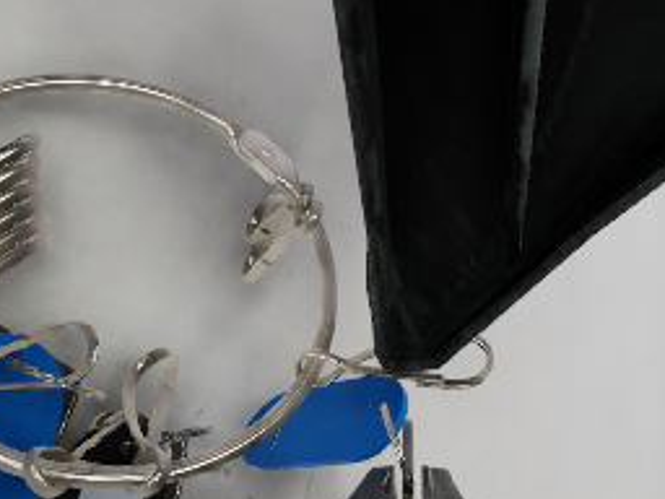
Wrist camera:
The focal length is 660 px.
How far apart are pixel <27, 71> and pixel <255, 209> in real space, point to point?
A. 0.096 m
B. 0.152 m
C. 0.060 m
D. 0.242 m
C
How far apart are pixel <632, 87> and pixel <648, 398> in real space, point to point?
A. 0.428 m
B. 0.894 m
A
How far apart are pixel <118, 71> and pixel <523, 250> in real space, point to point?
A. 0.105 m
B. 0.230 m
A
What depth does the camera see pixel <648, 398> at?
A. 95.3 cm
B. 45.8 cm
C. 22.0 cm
B
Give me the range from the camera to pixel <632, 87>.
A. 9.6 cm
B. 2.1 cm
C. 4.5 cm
A
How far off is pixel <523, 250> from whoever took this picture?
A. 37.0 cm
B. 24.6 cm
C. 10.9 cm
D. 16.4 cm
C
